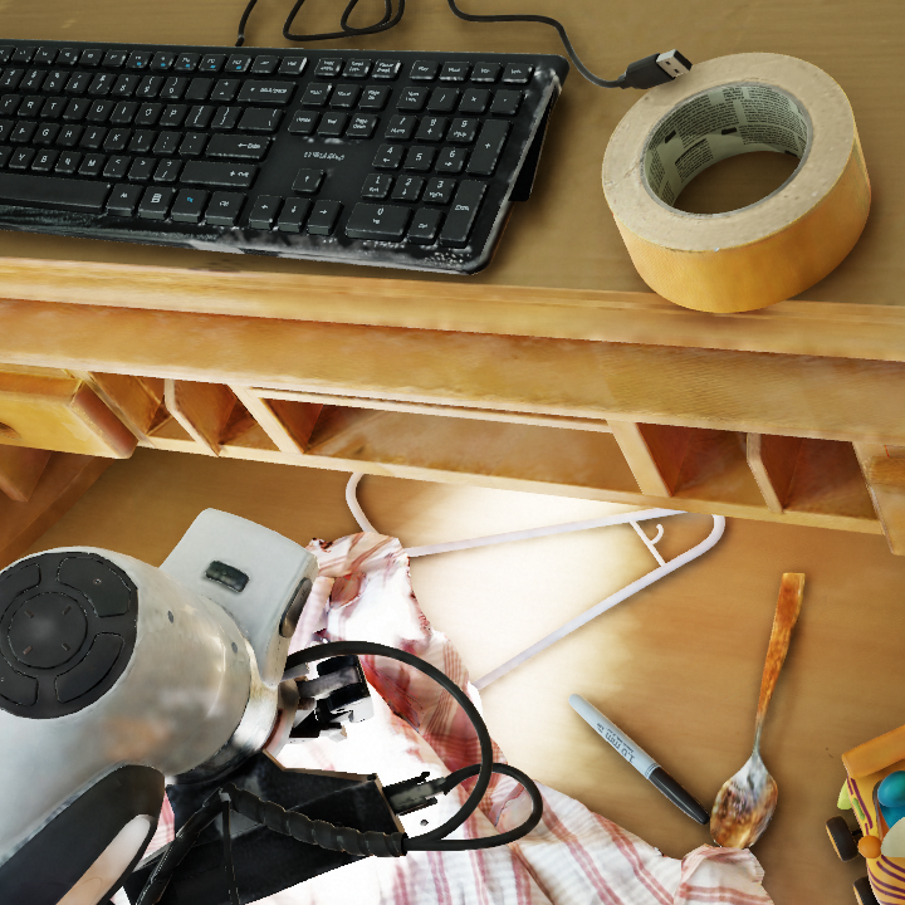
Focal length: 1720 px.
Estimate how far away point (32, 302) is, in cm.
106.0
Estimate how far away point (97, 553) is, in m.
0.689
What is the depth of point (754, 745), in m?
1.126
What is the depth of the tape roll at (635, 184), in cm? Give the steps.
Physical span ≈ 11.3 cm
Edges: (621, 233), (857, 132)
Span in the image = √((857 − 621)² + (233 − 132)²) = 257 px
Distance from the camera = focal length × physical span ÷ span in the image = 1720 × 11.3 ÷ 257 = 75.6 cm
